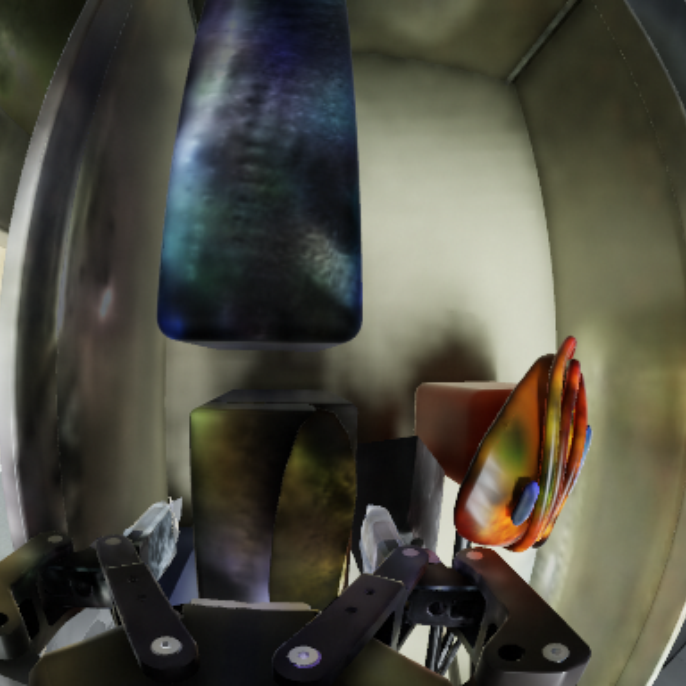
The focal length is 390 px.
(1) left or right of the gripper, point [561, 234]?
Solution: Right.
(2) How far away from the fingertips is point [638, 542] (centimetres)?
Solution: 24.3 cm.
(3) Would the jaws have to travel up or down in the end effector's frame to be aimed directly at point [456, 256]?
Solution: Up.
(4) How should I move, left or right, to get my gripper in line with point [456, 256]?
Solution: Right.
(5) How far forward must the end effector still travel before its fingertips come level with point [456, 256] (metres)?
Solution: 0.121 m.
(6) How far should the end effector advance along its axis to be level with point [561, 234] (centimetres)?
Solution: 10.6 cm.
